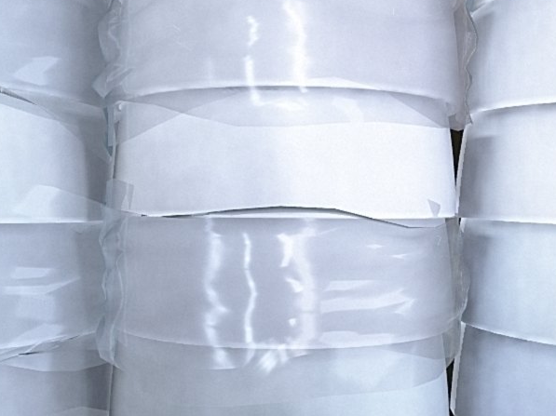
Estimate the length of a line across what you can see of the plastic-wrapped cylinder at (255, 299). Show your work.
Actual span ≈ 10.8 cm
Edge pixels: (106, 289), (462, 313)
Span in the image = √((462 − 106)² + (313 − 289)²) = 357 px
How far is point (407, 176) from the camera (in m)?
0.204
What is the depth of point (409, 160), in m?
0.206
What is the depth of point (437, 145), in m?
0.217
